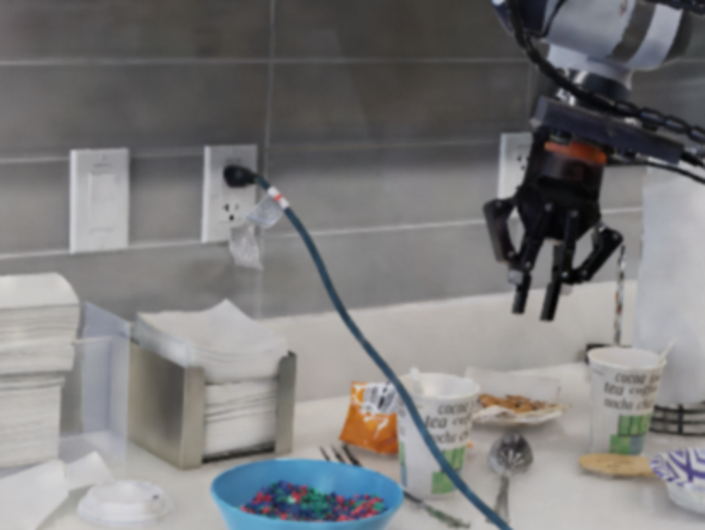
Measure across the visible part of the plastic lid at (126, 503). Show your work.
Real size ≈ 9.0 cm
Edges: (78, 503), (171, 503)
Apparent size = 171 - 78 = 93 px
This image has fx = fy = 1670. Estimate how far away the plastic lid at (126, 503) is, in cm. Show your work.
Distance from the camera = focal length · real size / apparent size = 1670 · 9.0 / 93 = 161.6 cm
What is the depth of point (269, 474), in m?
1.585
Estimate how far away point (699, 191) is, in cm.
195.0
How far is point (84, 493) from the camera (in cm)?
166.5
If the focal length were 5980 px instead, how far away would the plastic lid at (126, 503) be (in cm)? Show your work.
Distance from the camera = focal length · real size / apparent size = 5980 · 9.0 / 93 = 578.7 cm
